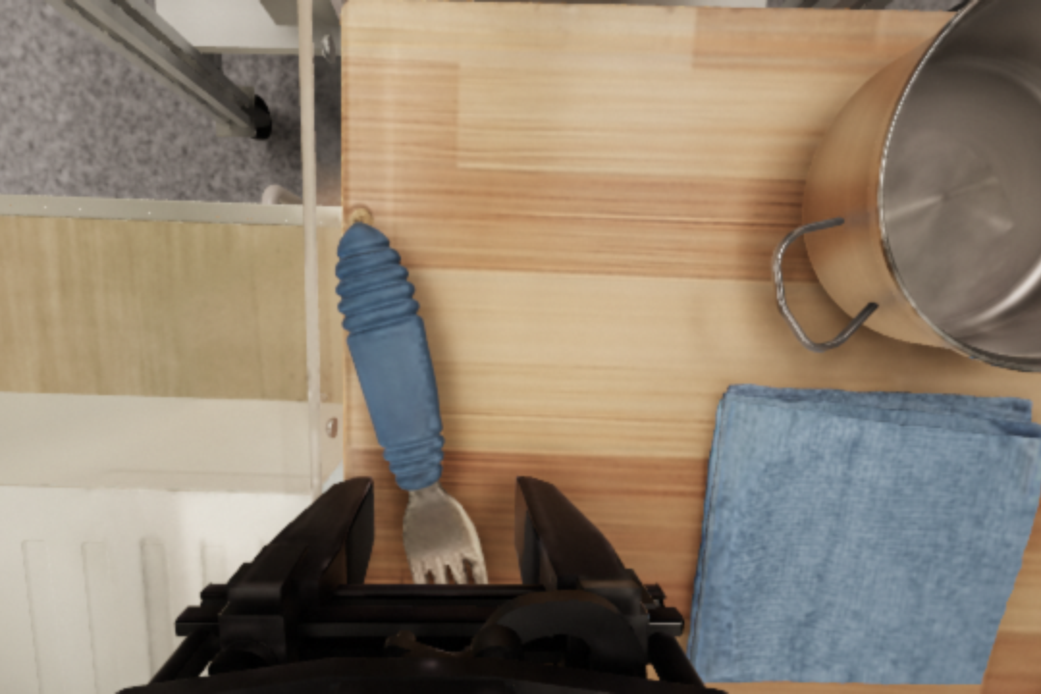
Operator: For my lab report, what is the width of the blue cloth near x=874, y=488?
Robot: about 10.7 centimetres
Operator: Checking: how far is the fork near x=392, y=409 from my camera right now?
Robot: about 11.6 centimetres
